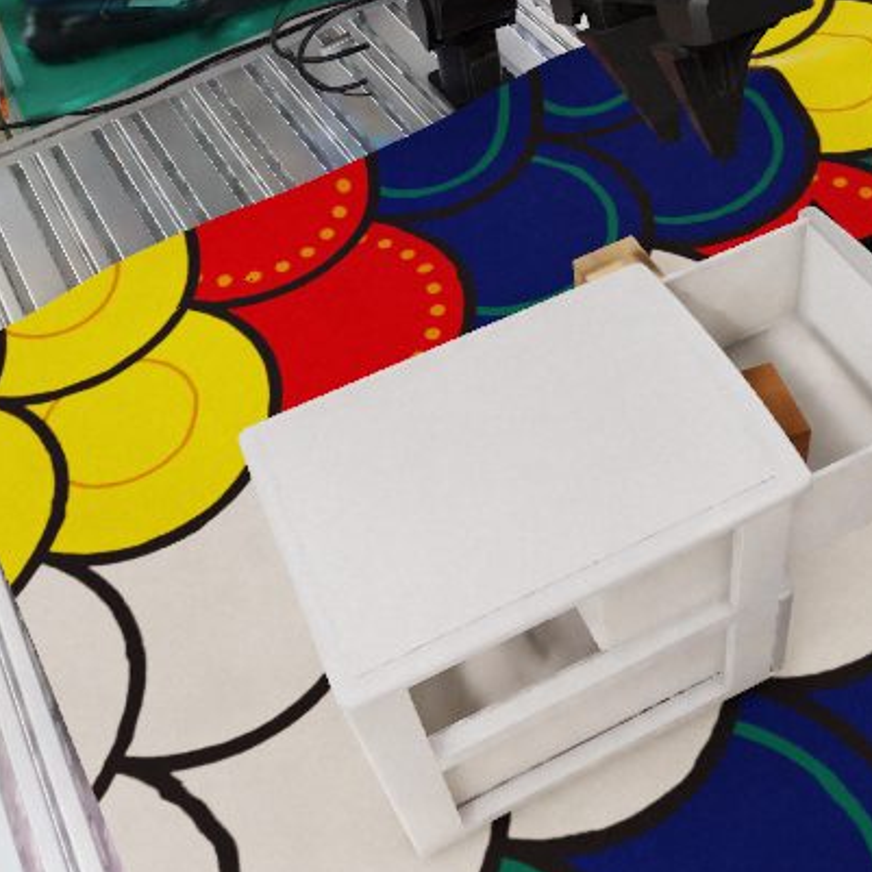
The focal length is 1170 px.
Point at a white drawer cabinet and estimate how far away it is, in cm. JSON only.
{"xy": [594, 457], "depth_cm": 55.8}
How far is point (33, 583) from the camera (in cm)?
77.9
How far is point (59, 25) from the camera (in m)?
1.30
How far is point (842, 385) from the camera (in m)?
0.69
